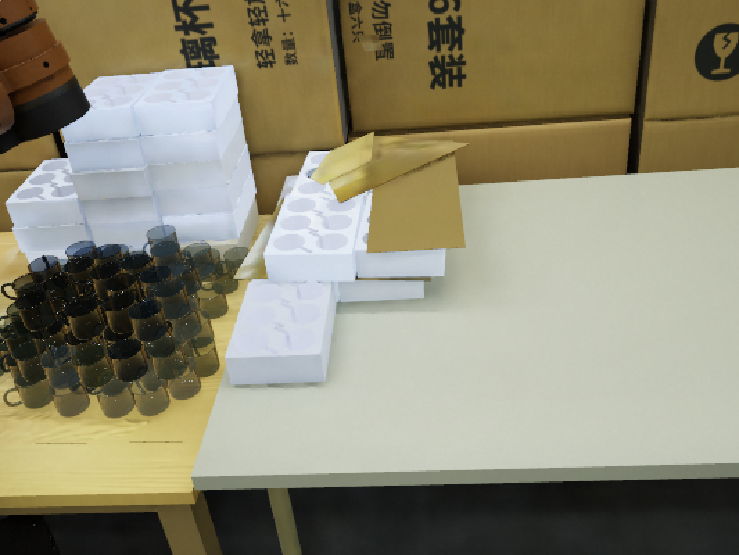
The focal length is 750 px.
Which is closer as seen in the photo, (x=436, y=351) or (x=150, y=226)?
(x=436, y=351)

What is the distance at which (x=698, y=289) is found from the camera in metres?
1.284

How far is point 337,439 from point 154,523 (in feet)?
3.641

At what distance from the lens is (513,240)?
147.1cm

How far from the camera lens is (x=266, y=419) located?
3.640 feet

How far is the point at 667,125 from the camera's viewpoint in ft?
5.373

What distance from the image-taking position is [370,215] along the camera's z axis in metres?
1.365

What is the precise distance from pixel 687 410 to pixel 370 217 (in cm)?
61.2

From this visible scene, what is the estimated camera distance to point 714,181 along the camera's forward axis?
5.249 ft

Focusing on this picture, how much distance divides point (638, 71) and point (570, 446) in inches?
39.12

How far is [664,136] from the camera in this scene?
5.418ft

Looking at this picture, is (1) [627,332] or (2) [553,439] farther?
(1) [627,332]

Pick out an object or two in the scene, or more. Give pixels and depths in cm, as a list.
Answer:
- white foam block (264,335): 120.4 cm
- brown cardboard sheet (395,156): 156.5 cm

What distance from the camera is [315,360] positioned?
1.145 meters

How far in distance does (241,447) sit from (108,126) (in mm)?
712

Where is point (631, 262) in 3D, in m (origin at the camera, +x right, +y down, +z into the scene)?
(0.475, -0.026, 1.369)

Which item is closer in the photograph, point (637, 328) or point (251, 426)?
point (251, 426)

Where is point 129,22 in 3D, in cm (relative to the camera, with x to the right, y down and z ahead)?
(-49.2, -52.2, 153.5)
